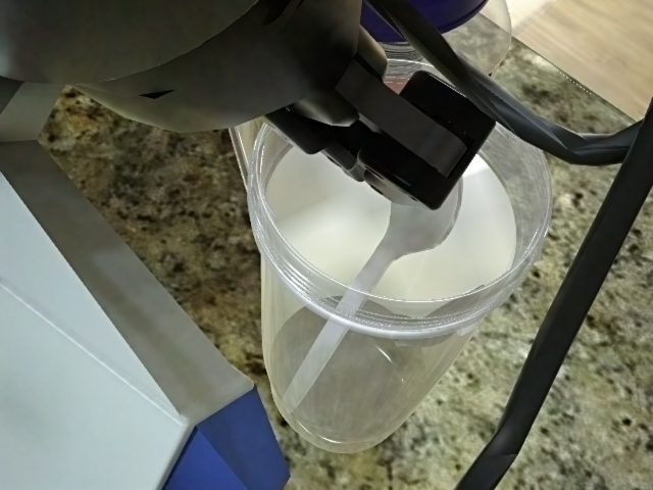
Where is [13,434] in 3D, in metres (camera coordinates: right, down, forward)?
(-0.049, 0.030, 0.142)

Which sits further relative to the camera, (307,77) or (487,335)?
(487,335)

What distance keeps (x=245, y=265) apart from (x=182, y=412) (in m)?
0.361

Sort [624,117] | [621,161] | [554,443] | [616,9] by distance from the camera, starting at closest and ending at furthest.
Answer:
[621,161], [554,443], [624,117], [616,9]

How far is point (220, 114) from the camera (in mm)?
188

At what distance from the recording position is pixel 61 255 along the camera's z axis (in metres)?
0.138

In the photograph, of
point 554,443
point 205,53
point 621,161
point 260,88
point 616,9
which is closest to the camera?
point 621,161

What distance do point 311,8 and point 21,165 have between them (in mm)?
61

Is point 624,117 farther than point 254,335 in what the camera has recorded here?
Yes

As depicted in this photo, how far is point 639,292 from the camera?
50.5 centimetres

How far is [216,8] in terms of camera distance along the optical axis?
13.3 cm

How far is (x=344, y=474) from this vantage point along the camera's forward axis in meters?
0.435

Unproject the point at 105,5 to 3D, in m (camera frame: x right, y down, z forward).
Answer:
(-0.029, -0.032, 0.119)

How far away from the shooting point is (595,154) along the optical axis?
132 millimetres

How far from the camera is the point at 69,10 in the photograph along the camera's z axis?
11.8 centimetres

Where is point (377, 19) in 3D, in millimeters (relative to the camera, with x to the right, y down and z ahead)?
(20, -91, 367)

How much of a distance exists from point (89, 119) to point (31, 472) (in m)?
0.414

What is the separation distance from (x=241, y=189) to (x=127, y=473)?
387mm

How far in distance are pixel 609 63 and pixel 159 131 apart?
0.384 metres

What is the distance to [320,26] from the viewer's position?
179 millimetres

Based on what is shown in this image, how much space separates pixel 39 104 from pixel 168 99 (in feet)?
0.088

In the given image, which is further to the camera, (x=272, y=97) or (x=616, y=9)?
(x=616, y=9)

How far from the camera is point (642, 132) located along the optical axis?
124mm
